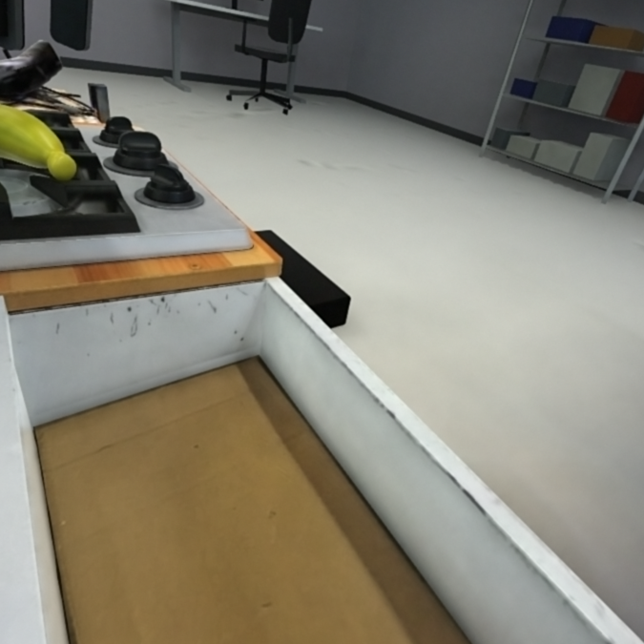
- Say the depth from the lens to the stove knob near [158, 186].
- 0.334 m
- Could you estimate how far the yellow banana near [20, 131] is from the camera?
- 0.284 m
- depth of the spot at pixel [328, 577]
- 0.222 m
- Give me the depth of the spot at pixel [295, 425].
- 0.299 m
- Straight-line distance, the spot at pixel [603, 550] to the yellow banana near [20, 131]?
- 1.034 m
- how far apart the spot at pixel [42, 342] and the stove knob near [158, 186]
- 0.137 m
